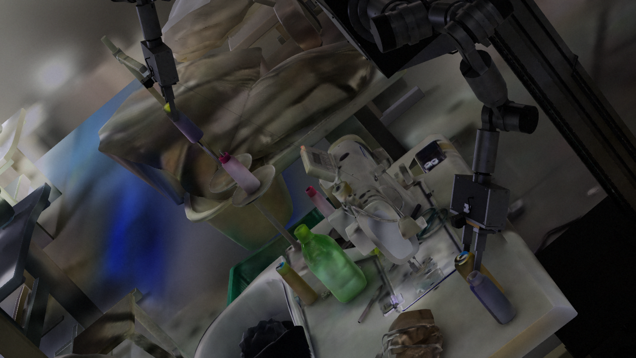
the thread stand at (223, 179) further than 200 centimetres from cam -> Yes
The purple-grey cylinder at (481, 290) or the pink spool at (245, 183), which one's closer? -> The purple-grey cylinder
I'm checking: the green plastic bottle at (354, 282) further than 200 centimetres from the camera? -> Yes
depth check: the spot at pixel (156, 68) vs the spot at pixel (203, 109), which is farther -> The spot at pixel (203, 109)
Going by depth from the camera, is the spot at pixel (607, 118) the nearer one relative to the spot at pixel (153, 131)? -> Yes
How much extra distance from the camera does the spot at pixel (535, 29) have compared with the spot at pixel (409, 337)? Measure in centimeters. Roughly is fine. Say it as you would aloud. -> Forty centimetres
